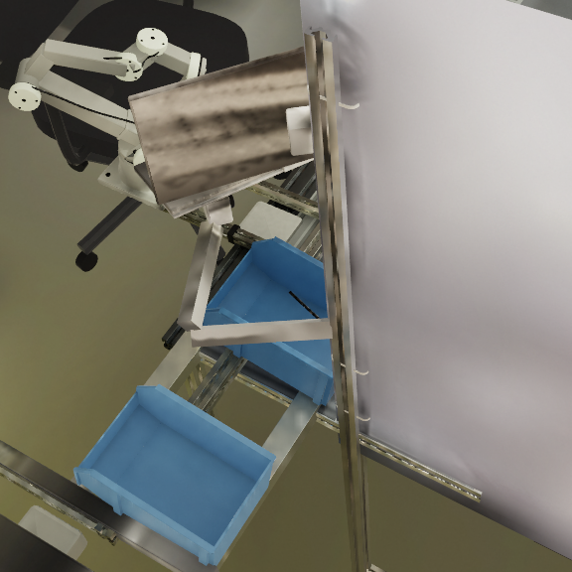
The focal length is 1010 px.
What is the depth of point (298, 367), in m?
1.49
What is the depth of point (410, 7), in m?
0.83
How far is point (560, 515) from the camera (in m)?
1.37
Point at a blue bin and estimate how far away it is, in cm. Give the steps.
Location: (183, 446)
Edges: (107, 429), (248, 516)
Size in pixels = sqrt((248 - 107)**2 + (516 - 429)**2) = 166 px
Real size ~ 24.0 cm
Distance from the camera = focal length * real size / size in pixels = 1010 * 24.0 / 166 = 146.0 cm
